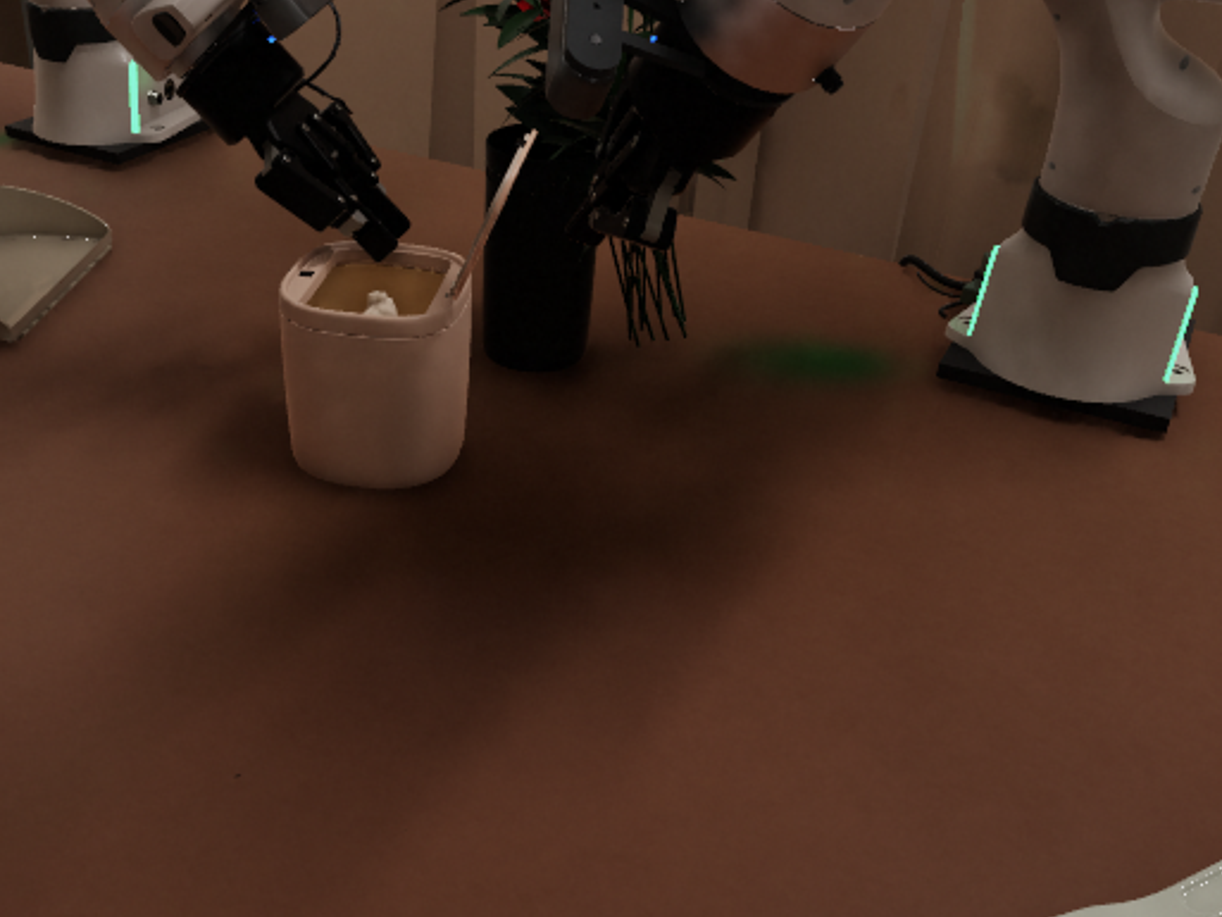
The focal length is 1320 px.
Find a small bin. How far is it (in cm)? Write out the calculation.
Location: (341, 398)
Endpoints: (290, 271), (471, 314)
Apparent size = √((471 − 290)² + (314 − 271)²) = 186 px
Real size ≈ 12.8 cm
Distance = focal length × real size ÷ apparent size = 1320 × 12.8 ÷ 186 = 90.8 cm
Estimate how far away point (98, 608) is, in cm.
79.5
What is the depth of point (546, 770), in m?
0.690
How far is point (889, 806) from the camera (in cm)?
67.4
